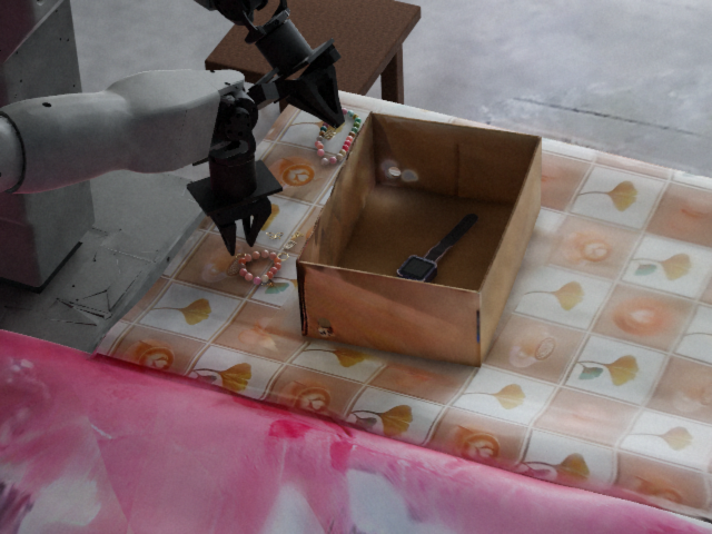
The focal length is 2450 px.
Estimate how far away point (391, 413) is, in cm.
284.9
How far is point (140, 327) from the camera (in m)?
2.995
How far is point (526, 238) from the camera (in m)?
3.084
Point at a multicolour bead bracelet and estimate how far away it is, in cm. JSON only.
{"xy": [346, 144], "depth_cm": 325.8}
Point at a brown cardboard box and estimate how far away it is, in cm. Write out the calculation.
Position in the image: (421, 204)
Endpoints: (317, 217), (523, 254)
Size in pixels = sqrt((523 - 317)**2 + (254 - 217)**2) = 209 px
Real size ~ 26.3 cm
Depth = focal length * real size / size in pixels = 2450 * 26.3 / 209 = 308.3 cm
